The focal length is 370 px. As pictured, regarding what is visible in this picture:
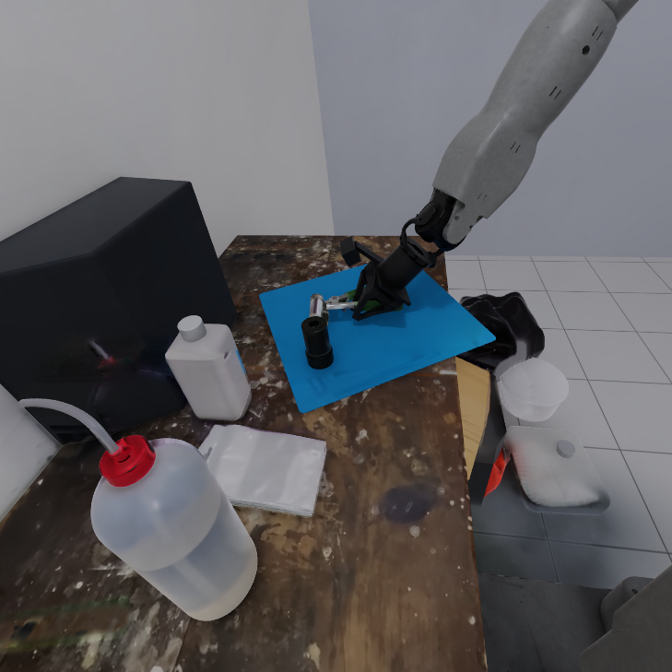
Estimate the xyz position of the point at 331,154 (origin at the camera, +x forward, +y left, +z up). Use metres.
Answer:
(1.893, 0.017, 0.989)

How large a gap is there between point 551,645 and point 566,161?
1905 millimetres

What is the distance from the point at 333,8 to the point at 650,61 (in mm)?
1376

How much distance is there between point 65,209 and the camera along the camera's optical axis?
50.6 cm

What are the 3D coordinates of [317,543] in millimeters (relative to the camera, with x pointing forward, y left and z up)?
(429, 17, -219)

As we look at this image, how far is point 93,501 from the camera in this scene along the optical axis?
0.280 metres

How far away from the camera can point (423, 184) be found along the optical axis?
6.271 ft

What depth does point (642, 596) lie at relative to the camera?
1.093ft

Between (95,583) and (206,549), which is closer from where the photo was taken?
(206,549)

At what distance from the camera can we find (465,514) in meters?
0.429

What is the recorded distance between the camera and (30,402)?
0.907ft

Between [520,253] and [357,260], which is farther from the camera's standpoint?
[520,253]

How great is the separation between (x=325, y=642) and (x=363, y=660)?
36 mm

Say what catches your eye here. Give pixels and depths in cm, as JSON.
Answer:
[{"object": "white plastic bottle", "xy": [213, 381], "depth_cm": 49.7}, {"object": "black cylindrical crimp holder", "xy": [320, 358], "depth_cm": 59.4}, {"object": "large translucent plastic bottle", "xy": [206, 575], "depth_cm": 33.2}]

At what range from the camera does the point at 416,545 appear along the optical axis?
0.414 meters

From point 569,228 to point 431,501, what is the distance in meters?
2.062

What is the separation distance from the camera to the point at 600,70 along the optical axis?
1.425 metres
